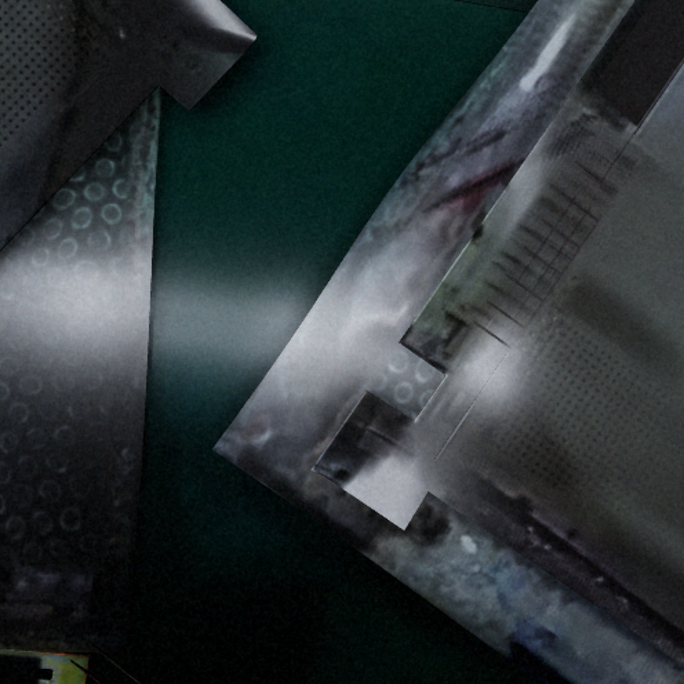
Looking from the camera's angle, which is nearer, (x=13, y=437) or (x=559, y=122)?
(x=559, y=122)

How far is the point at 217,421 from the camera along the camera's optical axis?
223 mm

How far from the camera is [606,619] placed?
21.1 centimetres

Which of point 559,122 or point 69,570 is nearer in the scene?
point 559,122

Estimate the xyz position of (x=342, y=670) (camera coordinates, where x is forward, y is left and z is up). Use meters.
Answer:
(0.231, -0.001, -0.117)

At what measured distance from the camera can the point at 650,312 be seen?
0.659ft

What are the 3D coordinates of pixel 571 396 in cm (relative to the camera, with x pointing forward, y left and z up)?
(20.2, -7.6, -1.8)

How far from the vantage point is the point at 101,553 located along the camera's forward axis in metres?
0.222

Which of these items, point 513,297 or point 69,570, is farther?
point 69,570

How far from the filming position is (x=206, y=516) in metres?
0.225

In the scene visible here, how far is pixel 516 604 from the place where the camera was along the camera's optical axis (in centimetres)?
21.0

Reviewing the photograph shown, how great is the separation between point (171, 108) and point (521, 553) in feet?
0.631

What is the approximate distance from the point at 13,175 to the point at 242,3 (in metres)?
0.098

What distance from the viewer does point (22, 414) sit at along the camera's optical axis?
218 mm

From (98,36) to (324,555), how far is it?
196 mm

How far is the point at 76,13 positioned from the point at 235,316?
115mm

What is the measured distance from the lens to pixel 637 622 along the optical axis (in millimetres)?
207

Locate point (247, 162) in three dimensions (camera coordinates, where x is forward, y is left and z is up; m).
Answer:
(0.216, 0.033, 0.064)

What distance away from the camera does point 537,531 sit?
204 mm

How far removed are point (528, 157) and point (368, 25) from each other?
0.078 m

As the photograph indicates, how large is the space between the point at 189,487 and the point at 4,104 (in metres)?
0.144
